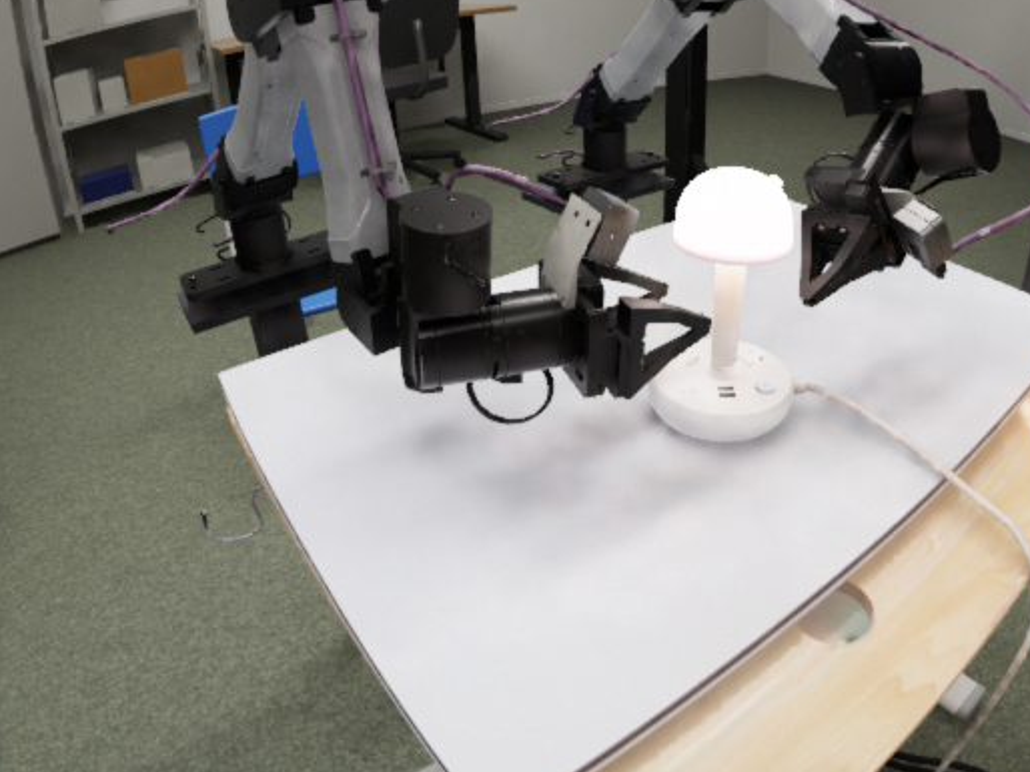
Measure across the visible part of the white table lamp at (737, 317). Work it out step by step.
Actual size ≈ 19.8 cm
Endpoints: (717, 440), (761, 172)
Apparent size = √((761 - 717)² + (440 - 172)²) = 272 px
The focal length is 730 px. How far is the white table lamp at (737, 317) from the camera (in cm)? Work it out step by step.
Distance from the camera = focal length × actual size / apparent size = 730 × 19.8 / 272 = 53.1 cm
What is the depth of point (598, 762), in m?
0.328
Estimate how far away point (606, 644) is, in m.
0.387
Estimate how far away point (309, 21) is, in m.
0.433
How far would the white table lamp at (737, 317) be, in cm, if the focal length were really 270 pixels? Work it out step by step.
Distance from the camera = focal length × actual size / apparent size = 270 × 19.8 / 272 = 19.7 cm
